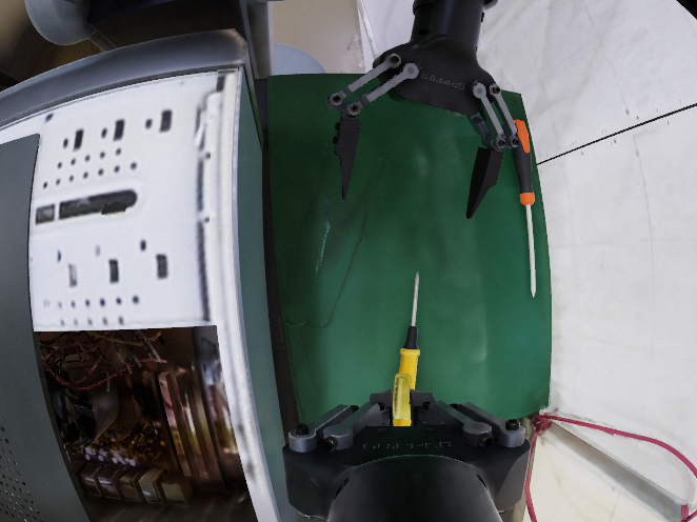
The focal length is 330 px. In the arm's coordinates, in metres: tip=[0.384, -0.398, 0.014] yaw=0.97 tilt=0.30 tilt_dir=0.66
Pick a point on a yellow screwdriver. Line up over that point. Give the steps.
Yellow screwdriver: pixel (407, 354)
Spot straight below the gripper: (365, 352)
Offset right in the image ≈ 0.039 m
Offset up in the image ≈ -0.001 m
Image right, in the arm's axes = (cos(yaw), sin(yaw)) = (cos(0.97), sin(0.97)) = (0.565, 0.825)
Image up, in the arm's axes = (-sin(yaw), cos(yaw)) = (-0.825, 0.565)
Move = offset right × image right + offset up × image up = 0.039 × (0.565, 0.825) + (-0.001) × (-0.825, 0.565) = (0.023, 0.032) m
Target = tip + move = (0.384, -0.398) + (0.023, 0.032) = (0.407, -0.366) m
Distance to move = √(0.023² + 0.032²) = 0.039 m
Lined up before moving (within 0.02 m)? 0.039 ≥ 0.02, so no
